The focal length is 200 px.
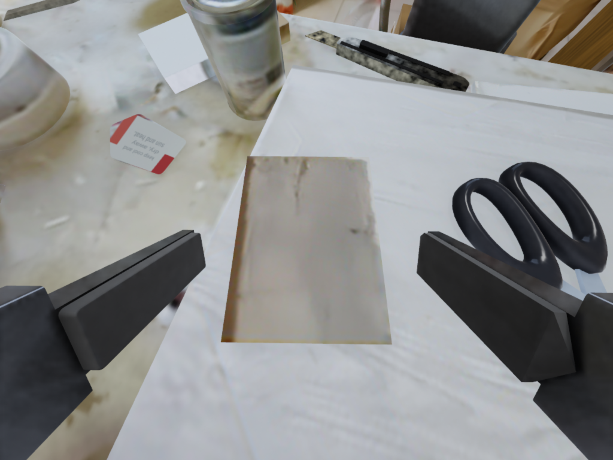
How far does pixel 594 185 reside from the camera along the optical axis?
0.454 feet

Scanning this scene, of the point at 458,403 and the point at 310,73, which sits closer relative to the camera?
the point at 458,403

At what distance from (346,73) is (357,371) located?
223 mm

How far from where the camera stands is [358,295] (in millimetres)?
87

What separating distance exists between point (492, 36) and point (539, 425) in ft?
1.346

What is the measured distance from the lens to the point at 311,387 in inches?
3.89

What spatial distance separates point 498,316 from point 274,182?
9.7 cm

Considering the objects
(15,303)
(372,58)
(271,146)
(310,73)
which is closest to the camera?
(15,303)

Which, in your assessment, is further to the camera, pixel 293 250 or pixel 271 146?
pixel 271 146

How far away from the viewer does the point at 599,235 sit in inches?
4.47

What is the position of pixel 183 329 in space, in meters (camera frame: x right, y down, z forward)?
(-0.065, 0.053, 0.108)

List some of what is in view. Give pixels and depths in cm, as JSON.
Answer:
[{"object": "brown block", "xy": [288, 285], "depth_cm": 8.9}, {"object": "black handled scissors", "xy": [520, 209], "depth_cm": 11.9}]

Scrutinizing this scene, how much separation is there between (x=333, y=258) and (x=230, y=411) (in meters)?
0.087

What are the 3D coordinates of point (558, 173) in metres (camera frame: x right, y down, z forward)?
(0.157, -0.035, 0.127)

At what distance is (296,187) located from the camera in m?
0.106

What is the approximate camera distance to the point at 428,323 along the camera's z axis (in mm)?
109

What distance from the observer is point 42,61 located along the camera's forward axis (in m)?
0.222

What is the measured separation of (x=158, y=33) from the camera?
239 millimetres
